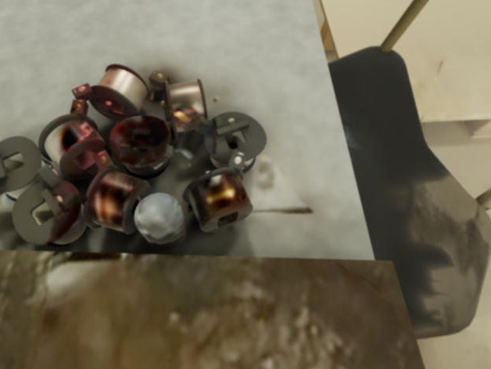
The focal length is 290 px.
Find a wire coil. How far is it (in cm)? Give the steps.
Position in the image: (55, 206)
Endpoints: (23, 191), (79, 238)
Size in the image = √((79 − 23)² + (238 − 191)²) = 73 px
Actual size ≈ 3.8 cm
Depth = focal length × actual size / size in the image = 290 × 3.8 / 73 = 15.1 cm
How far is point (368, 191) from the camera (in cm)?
44.0
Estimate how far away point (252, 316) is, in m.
0.124
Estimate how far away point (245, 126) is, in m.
0.167
